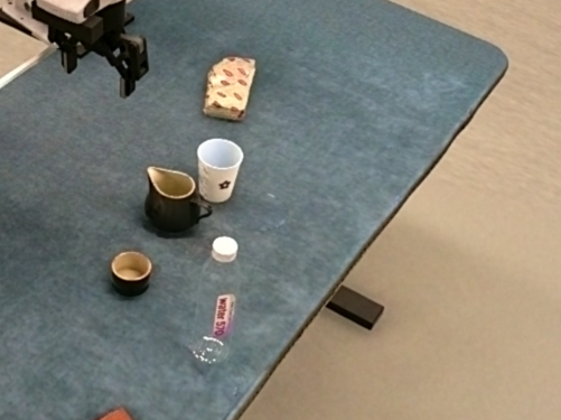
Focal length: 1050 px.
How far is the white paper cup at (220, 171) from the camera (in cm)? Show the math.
Actual size ~ 10.1 cm
Opposite edges: (220, 139), (220, 201)
Size in the image = 201 - 139 = 62 px
Distance from the camera = focal length * actual size / size in the image = 1050 * 10.1 / 62 = 171.0 cm
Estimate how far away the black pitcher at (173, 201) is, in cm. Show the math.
Actual size ~ 10.8 cm
Opposite edges: (144, 198), (210, 205)
Size in the image = sqrt((210 - 144)**2 + (205 - 198)**2) = 66 px
Distance from the camera = focal length * actual size / size in the image = 1050 * 10.8 / 66 = 171.8 cm
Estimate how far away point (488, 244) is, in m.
2.841
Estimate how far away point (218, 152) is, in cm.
171.4
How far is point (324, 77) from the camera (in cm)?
200.5
